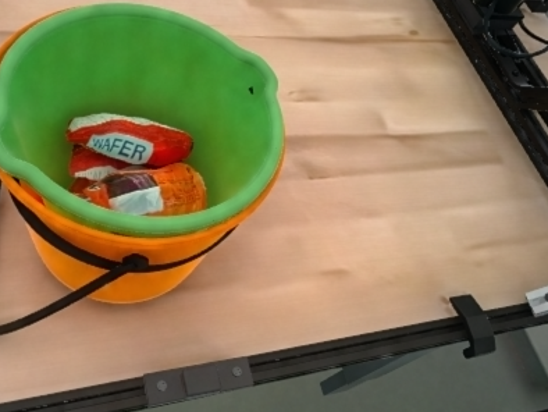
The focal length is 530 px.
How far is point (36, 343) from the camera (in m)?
0.36
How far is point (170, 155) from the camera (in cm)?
37.8
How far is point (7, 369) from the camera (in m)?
0.35
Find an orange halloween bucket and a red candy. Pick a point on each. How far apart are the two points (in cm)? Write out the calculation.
Orange halloween bucket: pixel (109, 286), depth ≈ 34.6 cm
Red candy: pixel (142, 145), depth ≈ 36.4 cm
Offset across the image ≈ 9.6 cm
Depth offset = 36.4 − 34.6 = 1.8 cm
Total distance = √(offset across the image² + depth offset²) = √(9.6² + 1.8²) = 9.8 cm
